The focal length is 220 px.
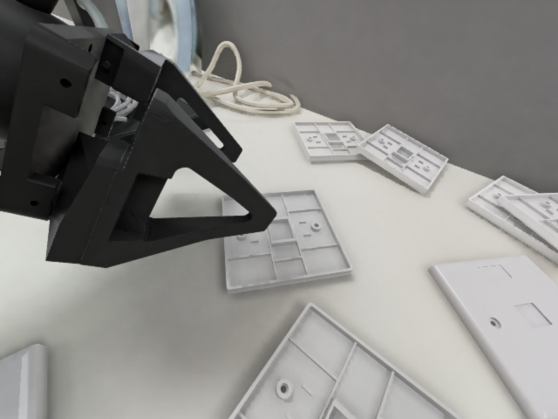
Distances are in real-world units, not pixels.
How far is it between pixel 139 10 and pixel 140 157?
44.5 cm

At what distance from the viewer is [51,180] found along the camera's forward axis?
0.261ft

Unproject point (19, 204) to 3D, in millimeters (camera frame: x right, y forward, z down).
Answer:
(-90, 78, -2)

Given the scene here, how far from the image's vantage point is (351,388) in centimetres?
11.6

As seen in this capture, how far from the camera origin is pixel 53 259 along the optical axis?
7.7cm

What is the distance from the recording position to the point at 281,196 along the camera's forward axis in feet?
0.700

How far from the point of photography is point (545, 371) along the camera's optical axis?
12.5 centimetres

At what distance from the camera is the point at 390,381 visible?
11.7cm

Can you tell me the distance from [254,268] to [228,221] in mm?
58

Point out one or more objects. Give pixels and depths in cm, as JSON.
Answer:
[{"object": "cream cord", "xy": [251, 85], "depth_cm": 36.9}, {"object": "white faceplate", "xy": [334, 133], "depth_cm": 30.4}]

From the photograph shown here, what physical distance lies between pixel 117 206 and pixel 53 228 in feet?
0.085

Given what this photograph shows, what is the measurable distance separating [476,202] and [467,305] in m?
0.137

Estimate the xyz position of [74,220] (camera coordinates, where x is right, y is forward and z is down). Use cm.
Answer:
(-6.4, 7.1, 0.3)

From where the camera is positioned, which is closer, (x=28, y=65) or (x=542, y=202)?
(x=28, y=65)

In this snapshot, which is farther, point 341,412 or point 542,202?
point 542,202

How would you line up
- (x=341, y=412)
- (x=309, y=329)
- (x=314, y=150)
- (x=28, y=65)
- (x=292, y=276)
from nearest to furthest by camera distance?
(x=28, y=65) < (x=341, y=412) < (x=309, y=329) < (x=292, y=276) < (x=314, y=150)

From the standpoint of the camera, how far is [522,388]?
4.68 inches

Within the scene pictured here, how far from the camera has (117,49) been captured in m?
0.100
